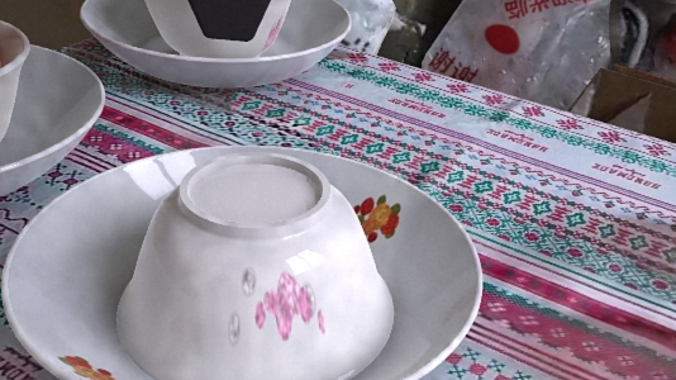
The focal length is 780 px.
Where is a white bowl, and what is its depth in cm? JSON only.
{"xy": [274, 252], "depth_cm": 26.6}
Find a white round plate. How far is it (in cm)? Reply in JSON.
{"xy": [90, 248], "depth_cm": 32.2}
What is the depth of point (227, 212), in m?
0.278
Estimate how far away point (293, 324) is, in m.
0.271
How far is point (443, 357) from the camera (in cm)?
26.1
